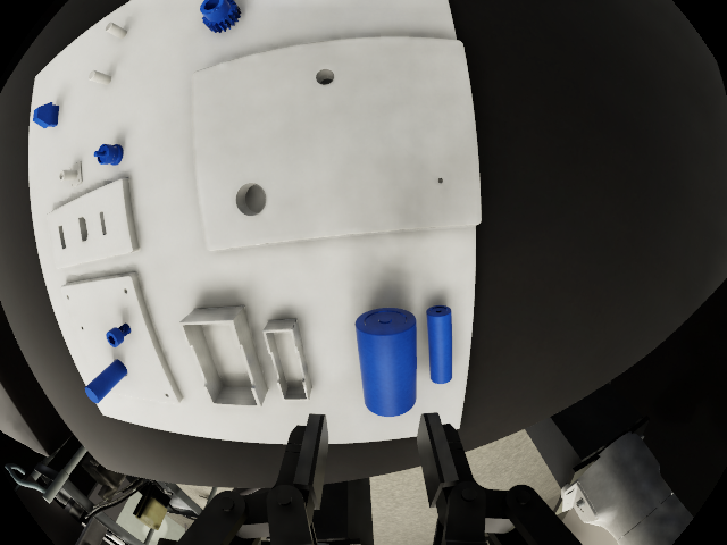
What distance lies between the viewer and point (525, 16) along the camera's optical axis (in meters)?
0.118

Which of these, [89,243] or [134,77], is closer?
[134,77]

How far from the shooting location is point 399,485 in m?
1.404

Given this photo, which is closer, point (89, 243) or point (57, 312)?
point (89, 243)

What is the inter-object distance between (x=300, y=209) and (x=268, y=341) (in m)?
0.079

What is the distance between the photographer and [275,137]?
125mm

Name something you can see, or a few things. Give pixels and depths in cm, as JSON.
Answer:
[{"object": "blue stepped cylinder", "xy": [106, 157], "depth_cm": 11.8}, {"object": "thin blue rod", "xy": [440, 328], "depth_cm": 15.6}, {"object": "thick blue cylinder", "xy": [386, 340], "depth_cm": 13.6}, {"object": "small blue gear", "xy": [218, 22], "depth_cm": 10.3}]

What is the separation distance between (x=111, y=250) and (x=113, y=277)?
2.1 cm

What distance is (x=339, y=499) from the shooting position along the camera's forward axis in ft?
1.171

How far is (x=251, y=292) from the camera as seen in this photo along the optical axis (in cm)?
16.2

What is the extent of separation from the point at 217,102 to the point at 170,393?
0.209 m

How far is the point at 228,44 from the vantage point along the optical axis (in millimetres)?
117

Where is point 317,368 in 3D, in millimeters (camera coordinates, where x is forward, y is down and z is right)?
(178, 63, -30)

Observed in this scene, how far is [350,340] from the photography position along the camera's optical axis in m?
0.172

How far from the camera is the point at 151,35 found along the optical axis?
107 mm

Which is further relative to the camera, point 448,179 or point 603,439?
point 603,439

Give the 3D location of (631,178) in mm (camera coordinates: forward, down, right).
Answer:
(152, -78, 223)

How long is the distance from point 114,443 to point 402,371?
406 millimetres
